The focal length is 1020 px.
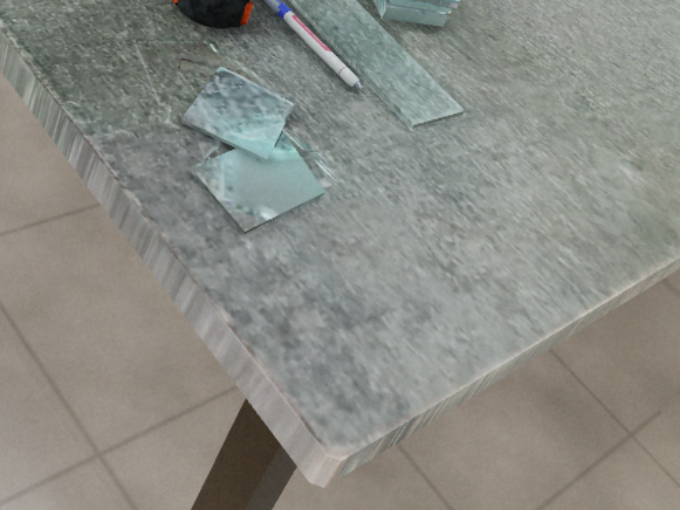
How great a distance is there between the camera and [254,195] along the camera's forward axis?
0.72 m

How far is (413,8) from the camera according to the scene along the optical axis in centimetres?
94.9

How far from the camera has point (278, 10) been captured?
2.868 feet

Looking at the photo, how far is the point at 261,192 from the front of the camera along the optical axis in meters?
0.72

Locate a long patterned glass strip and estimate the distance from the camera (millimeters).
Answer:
(424,96), 871 millimeters

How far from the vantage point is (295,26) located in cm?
87.0

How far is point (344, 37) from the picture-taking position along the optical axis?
0.89m

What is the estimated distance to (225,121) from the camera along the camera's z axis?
29.78 inches

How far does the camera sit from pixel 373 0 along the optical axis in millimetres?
957
